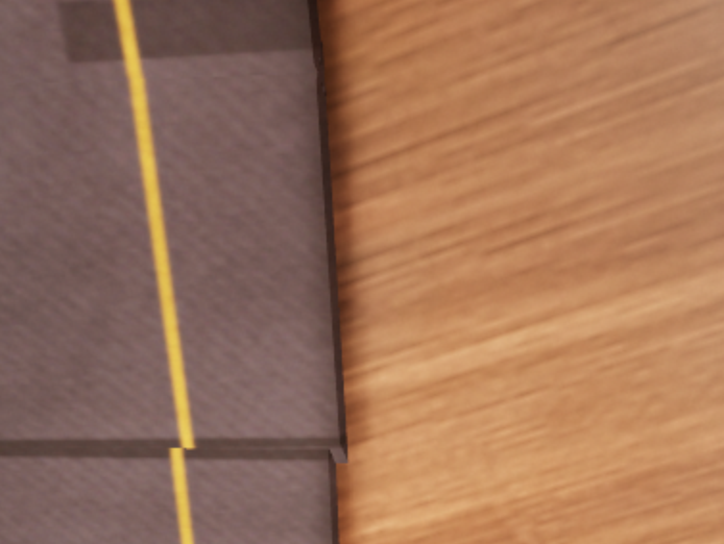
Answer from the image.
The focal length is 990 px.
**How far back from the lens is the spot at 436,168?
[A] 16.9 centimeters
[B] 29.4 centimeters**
[A]

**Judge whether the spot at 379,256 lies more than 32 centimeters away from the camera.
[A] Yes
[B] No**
[B]

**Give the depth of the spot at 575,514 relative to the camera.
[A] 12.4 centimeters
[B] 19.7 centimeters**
[B]

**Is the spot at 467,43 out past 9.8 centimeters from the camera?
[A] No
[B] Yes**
[B]

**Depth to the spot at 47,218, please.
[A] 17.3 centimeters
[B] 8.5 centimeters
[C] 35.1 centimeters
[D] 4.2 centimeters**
[A]

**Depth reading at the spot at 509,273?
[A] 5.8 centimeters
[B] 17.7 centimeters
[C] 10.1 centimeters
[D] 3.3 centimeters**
[B]

